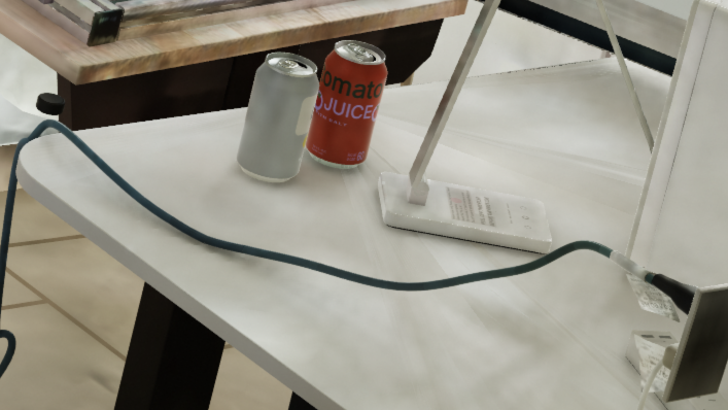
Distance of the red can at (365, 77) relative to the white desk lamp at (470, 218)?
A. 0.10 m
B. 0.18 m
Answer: B.
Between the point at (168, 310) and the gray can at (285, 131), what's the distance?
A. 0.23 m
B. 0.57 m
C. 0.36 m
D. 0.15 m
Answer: B.
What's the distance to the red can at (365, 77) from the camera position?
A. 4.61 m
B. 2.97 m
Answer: A.
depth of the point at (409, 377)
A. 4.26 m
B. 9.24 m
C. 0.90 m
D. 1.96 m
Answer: A.
